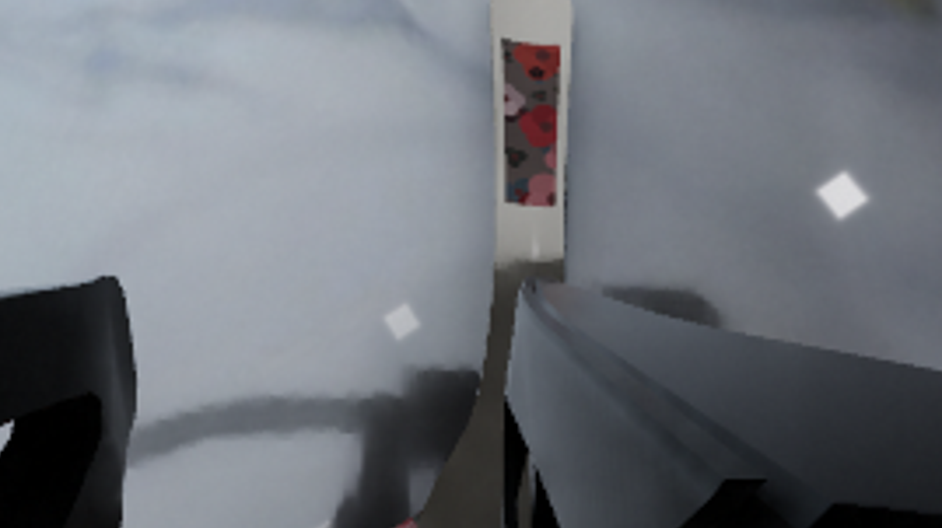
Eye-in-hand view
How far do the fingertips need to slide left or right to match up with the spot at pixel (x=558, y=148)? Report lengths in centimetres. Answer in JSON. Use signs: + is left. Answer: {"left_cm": -3.2}
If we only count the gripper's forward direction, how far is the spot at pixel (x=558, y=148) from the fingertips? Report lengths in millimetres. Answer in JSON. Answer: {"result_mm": 94}
